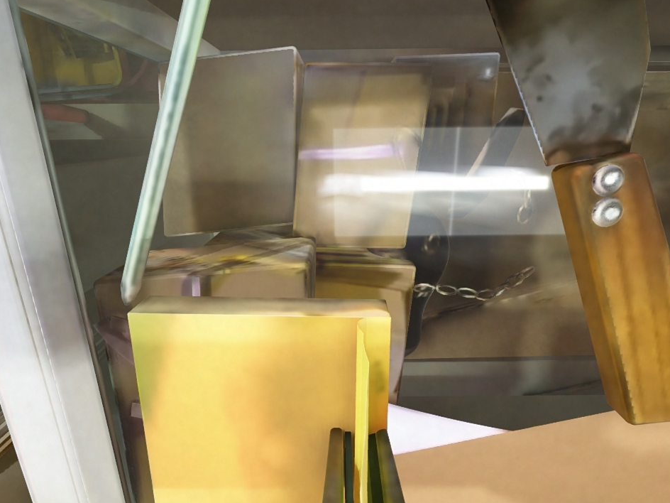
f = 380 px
Prompt: Which one is less deep in the scene, the spot at pixel column 133, row 298 or the spot at pixel column 281, row 465? Tell me briefly.
Response: Pretty sure it's the spot at pixel column 281, row 465.

Prompt: Of the paint scraper at column 655, row 376 and the white paper sheet at column 441, row 431, which lies nearer to the camera? Tell me briefly.
Response: The paint scraper sits closer.

Prompt: When you look at this photo, can you tell me which of the two, the spot at pixel column 187, row 405 or the spot at pixel column 658, row 247, is positioned farther away from the camera that took it? Tell me briefly.
Response: It would be the spot at pixel column 658, row 247.

